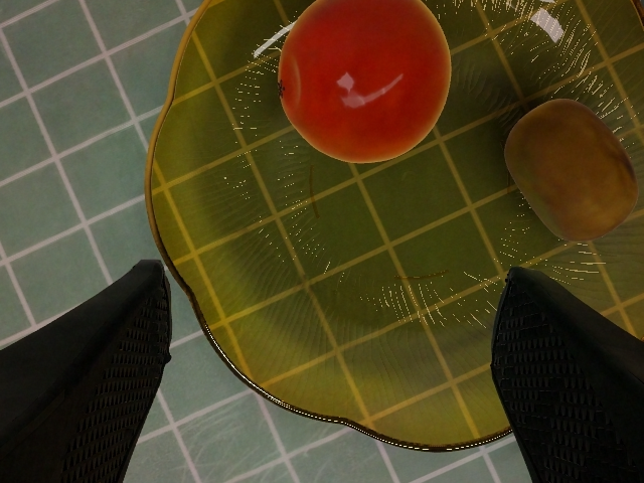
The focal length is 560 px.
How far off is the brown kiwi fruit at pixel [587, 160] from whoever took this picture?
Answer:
232 millimeters.
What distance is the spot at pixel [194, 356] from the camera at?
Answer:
292 millimeters.
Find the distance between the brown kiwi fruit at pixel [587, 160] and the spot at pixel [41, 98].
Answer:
272 millimeters.
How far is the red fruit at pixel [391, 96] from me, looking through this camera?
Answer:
215 millimeters.
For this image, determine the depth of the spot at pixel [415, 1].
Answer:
223 millimeters.
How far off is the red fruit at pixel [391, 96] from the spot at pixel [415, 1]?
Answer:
42 millimeters.
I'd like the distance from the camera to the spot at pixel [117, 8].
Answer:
297 millimeters.
